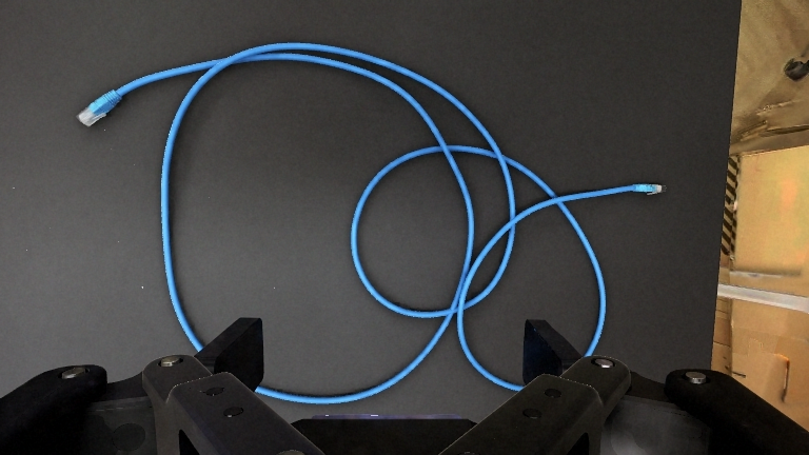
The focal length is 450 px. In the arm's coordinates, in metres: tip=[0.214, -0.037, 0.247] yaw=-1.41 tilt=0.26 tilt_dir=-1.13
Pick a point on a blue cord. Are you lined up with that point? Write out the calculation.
Blue cord: pixel (114, 97)
Spot straight below the gripper: (323, 254)
Error right in the picture ≈ -0.188 m
Error up in the picture ≈ 0.148 m
Picture right, in the arm's axes = (cos(yaw), sin(yaw)) = (cos(-1.41), sin(-1.41)) = (0.160, -0.987)
Picture up, in the arm's axes = (-sin(yaw), cos(yaw)) = (0.987, 0.160)
Move = error right × picture right + error up × picture up = -0.188 × (0.160, -0.987) + 0.148 × (0.987, 0.160) = (0.116, 0.209) m
Target = tip + move = (0.214, -0.037) + (0.116, 0.209) = (0.330, 0.172) m
Distance to move = √(0.116² + 0.209²) = 0.239 m
Lined up (within 0.02 m)? 0.239 ≥ 0.02, so no
